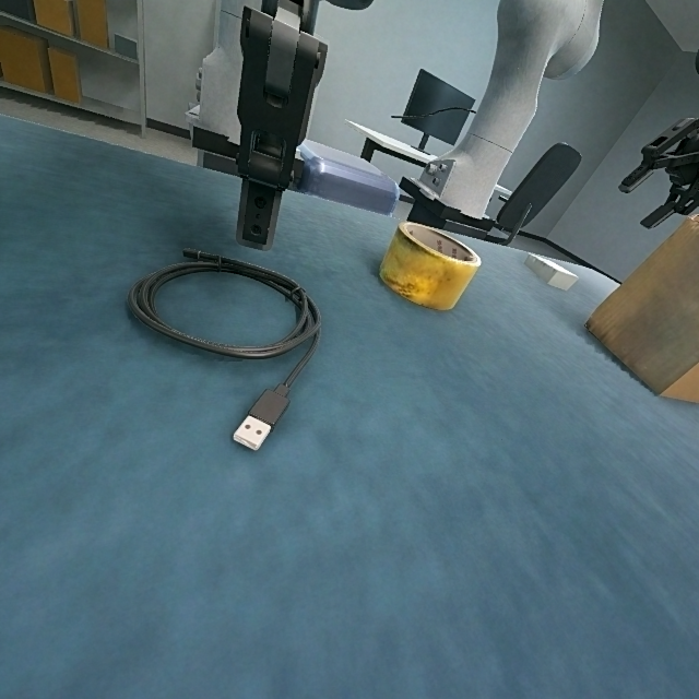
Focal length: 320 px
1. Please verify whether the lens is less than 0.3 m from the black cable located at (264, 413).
Yes
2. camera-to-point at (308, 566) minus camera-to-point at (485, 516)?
-0.042 m
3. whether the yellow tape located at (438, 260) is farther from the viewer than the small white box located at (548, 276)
No
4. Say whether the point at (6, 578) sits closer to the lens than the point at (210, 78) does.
Yes
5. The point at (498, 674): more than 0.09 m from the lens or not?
Yes
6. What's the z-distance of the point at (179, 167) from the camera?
0.386 m
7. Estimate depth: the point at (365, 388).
0.199 m
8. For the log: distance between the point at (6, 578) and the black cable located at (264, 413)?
0.089 m
